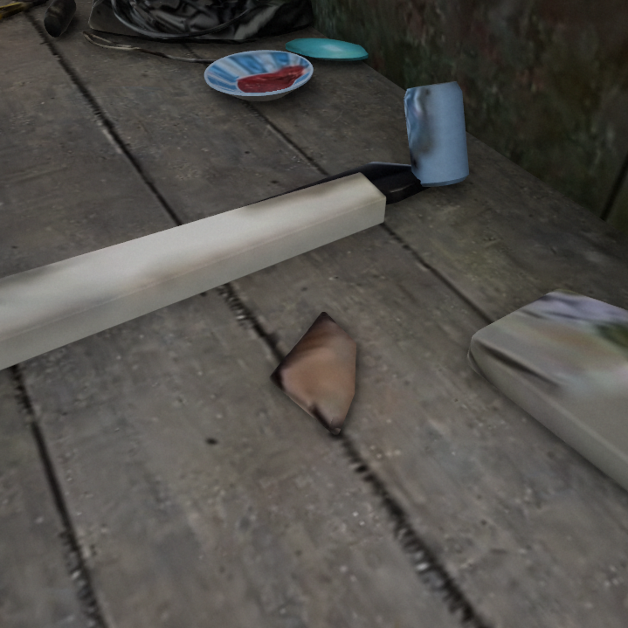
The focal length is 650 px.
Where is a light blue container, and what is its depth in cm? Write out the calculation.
Position in the image: (445, 155)
Edge pixels: (431, 84), (443, 185)
Size in pixels = √((443 - 431)² + (185 - 84)²) = 102 px
Actual size ≈ 7.9 cm
Depth = focal length · actual size / size in pixels = 650 · 7.9 / 102 = 50.3 cm
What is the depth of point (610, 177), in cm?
50.4
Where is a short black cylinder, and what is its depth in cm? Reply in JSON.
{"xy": [51, 21], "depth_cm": 74.2}
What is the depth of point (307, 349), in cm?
39.9
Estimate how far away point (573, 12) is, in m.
0.48
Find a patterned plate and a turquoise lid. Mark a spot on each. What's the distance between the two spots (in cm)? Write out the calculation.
Patterned plate: pixel (247, 80), depth ≈ 68.0 cm
Turquoise lid: pixel (349, 54), depth ≈ 71.7 cm
Offset across the image ≈ 11.6 cm
Depth offset = 71.7 - 68.0 = 3.7 cm
Total distance = √(offset across the image² + depth offset²) = √(11.6² + 3.7²) = 12.2 cm
